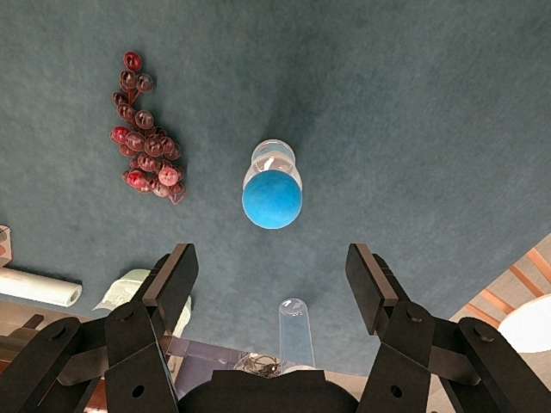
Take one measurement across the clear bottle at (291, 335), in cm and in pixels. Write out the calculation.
Actual size ≈ 5.3 cm
Endpoints: (279, 337), (310, 333)
Size in pixels = sqrt((310 - 279)^2 + (337 - 333)^2) = 31 px
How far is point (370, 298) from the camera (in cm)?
9.0
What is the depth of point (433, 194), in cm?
32.5
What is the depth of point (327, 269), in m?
0.392
